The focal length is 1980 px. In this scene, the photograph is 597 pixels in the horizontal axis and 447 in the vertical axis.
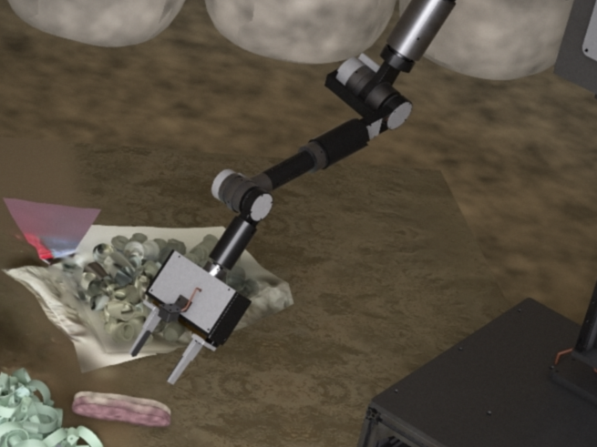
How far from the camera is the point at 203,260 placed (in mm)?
4290

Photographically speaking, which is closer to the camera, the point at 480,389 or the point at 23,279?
the point at 480,389

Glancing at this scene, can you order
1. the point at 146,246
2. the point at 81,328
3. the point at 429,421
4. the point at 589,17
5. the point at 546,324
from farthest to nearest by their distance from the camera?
the point at 146,246, the point at 81,328, the point at 546,324, the point at 429,421, the point at 589,17

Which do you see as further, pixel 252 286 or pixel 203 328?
pixel 252 286

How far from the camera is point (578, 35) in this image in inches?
119.59

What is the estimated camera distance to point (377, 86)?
330.7 cm

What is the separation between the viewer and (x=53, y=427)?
3.676 m

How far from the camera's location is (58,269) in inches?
165.77

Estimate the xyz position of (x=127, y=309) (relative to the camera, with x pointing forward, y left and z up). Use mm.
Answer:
(4040, 349, -177)

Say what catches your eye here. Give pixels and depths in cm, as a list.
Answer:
- pale green clip (2, 431): 359.7 cm

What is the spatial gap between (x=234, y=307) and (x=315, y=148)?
0.315m

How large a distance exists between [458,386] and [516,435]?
0.493 ft

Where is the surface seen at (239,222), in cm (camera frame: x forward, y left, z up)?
(307.2, 9.2, 0.1)

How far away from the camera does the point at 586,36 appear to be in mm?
3025

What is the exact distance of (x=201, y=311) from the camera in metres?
3.047

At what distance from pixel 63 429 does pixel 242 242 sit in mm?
757

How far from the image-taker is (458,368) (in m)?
3.509

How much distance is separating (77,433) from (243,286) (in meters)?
0.707
